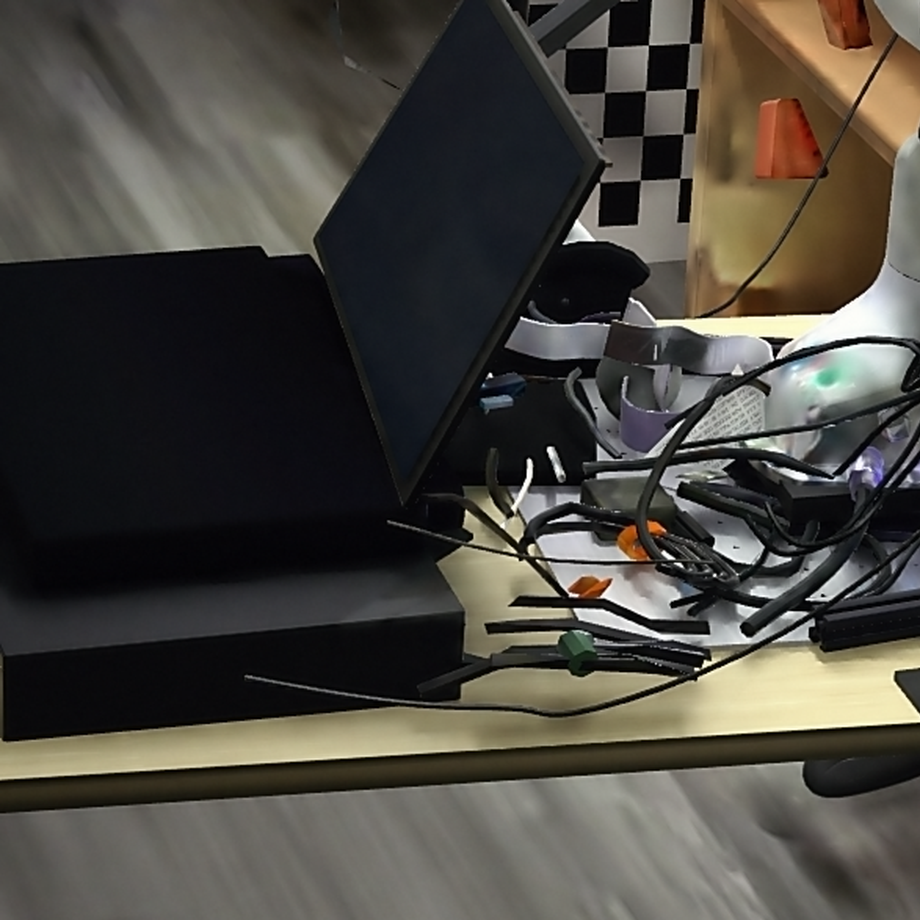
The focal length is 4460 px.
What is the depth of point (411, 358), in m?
2.98
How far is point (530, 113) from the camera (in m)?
2.98
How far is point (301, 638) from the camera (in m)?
2.84
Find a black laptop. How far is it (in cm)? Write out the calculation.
Position in the image: (132, 420)
Endpoints: (5, 526), (593, 189)
Apparent size = √((593 − 5)² + (526 − 189)²) = 678 px
True size ≈ 43.5 cm
Distance from the camera = focal length × true size / apparent size = 4460 × 43.5 / 678 = 286.2 cm
